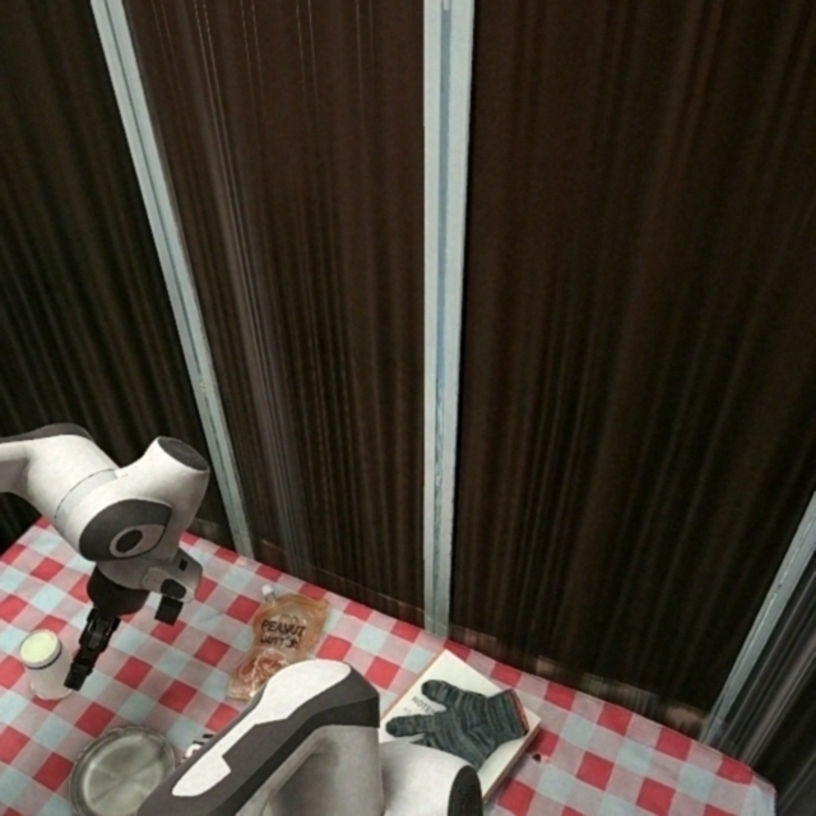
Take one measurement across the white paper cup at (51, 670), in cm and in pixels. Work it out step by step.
True size: about 10.4 cm
Edges: (36, 631), (62, 697)
Size in the image = sqrt((62 - 36)^2 + (697 - 631)^2) = 71 px
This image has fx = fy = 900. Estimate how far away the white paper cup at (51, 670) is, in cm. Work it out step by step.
Depth = focal length * true size / size in the image = 900 * 10.4 / 71 = 131.8 cm
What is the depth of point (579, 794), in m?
1.174
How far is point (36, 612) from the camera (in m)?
1.380
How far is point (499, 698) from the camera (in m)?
1.224
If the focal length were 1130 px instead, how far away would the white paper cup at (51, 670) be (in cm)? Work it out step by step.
Depth = focal length * true size / size in the image = 1130 * 10.4 / 71 = 165.5 cm
